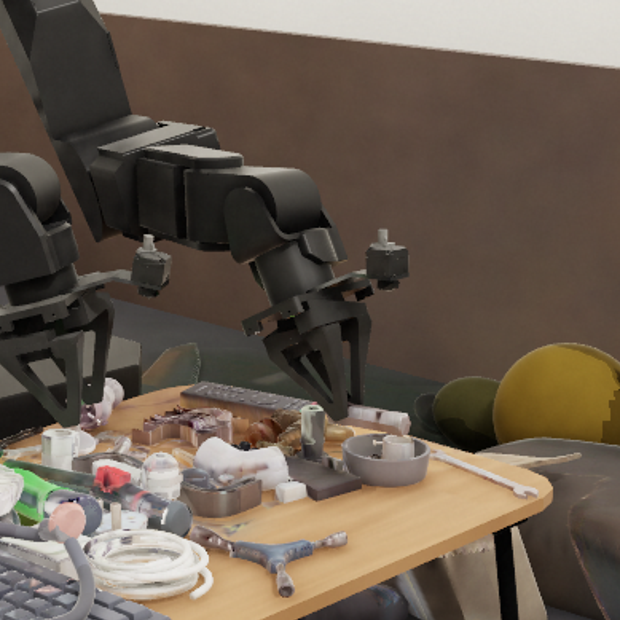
Q: Estimate the camera's range to the white charger cable seen at (0, 496).
A: 1.23 m
Q: If I'm looking through this camera, how far away is the point at (506, 533)?
A: 1.43 m
Q: Tell me how far into the scene the point at (499, 67) sits, measured from the camera.
A: 2.44 m
Q: depth check: the point at (493, 203) beyond the point at (145, 164)? Write 1 for yes and 0 for no.
A: 1
Q: Estimate the camera's range to the point at (427, 289).
A: 2.59 m
Q: How far from the camera would you say the point at (184, 83) is?
A: 2.87 m
